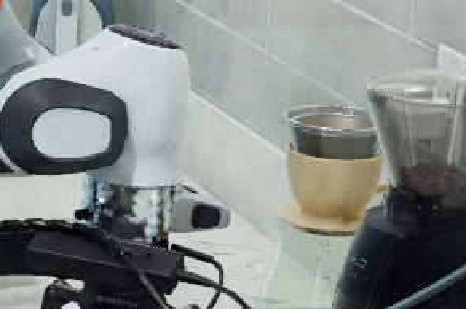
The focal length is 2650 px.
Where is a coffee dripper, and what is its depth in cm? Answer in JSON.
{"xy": [343, 198], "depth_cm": 266.8}
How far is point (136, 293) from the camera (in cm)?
235.6
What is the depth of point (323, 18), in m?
2.996
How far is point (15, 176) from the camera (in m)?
3.319
